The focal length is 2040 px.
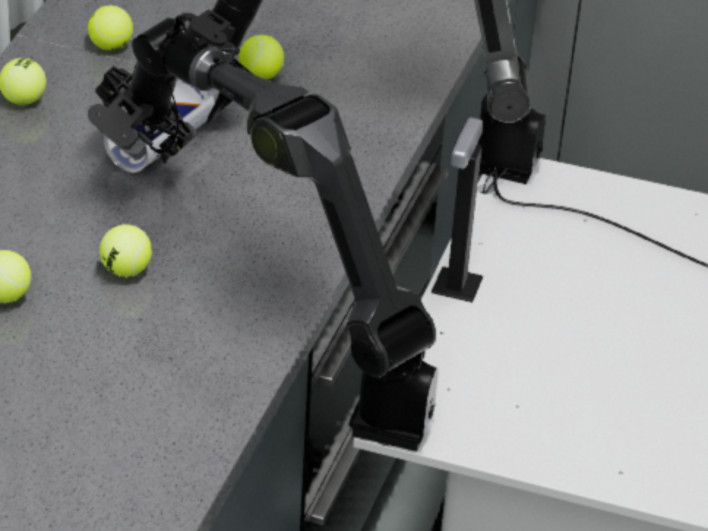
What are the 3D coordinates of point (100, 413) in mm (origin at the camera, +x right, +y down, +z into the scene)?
(-305, 177, 2452)

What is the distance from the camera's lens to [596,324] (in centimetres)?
278.4

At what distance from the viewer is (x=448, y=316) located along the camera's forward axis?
2.780m

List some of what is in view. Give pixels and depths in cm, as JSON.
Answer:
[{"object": "yellow tennis ball", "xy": [108, 24], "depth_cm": 303.1}]

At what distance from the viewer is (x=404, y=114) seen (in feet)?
9.787

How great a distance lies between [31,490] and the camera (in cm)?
234.5

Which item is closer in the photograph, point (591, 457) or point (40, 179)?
point (591, 457)

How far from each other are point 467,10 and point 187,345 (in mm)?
916

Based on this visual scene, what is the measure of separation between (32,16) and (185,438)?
3.187 ft

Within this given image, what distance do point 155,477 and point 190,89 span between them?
707mm

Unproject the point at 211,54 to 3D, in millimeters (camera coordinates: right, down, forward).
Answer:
(-179, -265, 2561)

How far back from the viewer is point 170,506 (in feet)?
7.667

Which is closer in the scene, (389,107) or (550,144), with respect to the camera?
(389,107)

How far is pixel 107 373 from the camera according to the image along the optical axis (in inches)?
98.75

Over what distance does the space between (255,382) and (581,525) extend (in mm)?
527

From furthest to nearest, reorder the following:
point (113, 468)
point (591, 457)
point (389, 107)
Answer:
1. point (389, 107)
2. point (591, 457)
3. point (113, 468)

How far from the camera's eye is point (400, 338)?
2.486m

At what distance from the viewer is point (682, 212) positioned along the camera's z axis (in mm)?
2993
